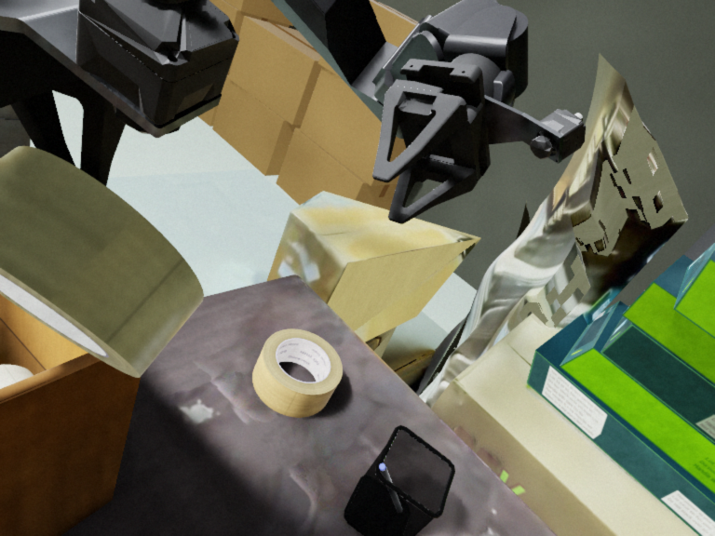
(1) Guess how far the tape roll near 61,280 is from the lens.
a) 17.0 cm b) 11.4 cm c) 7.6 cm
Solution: a)
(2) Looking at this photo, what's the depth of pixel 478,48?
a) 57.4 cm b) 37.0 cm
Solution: b)
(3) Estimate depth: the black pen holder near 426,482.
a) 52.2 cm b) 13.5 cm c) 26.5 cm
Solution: a)
